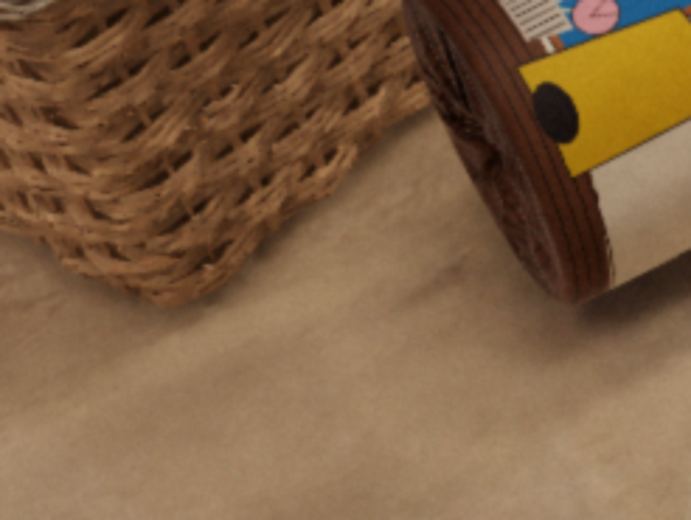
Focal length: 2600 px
From the camera's point of view, is point (639, 442) or point (372, 49) farther away?
1) point (372, 49)
2) point (639, 442)
1)
What distance is point (599, 144) from the camera at?
1) 428 mm
2) 744 mm
2)
For the log: distance between point (136, 147) and point (417, 324)?
1) 235 mm
2) 157 mm
3) 105 mm
4) 70 mm
3)
the depth at point (417, 324)?
1) 319 mm
2) 198 mm
3) 514 mm
4) 830 mm
4)
